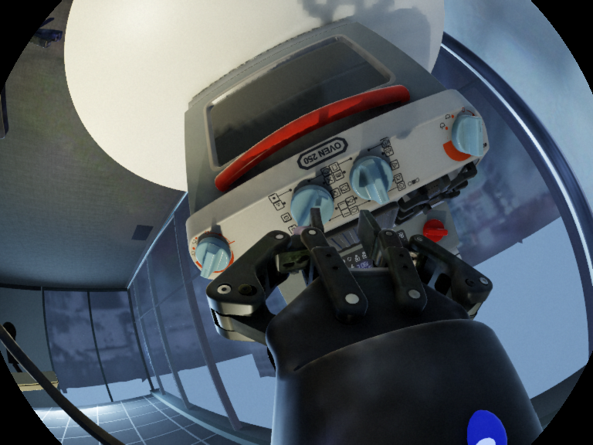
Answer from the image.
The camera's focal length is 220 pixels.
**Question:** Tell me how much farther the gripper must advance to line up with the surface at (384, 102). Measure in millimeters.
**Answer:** 89 mm

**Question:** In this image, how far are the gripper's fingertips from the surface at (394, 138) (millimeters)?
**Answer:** 93 mm

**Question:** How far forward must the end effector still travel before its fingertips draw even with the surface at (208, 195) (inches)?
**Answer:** 4.1 in

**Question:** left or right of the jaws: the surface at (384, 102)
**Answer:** Right

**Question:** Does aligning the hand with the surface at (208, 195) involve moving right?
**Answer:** No

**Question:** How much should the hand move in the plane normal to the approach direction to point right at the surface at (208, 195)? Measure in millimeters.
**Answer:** Left 147 mm, then down 14 mm

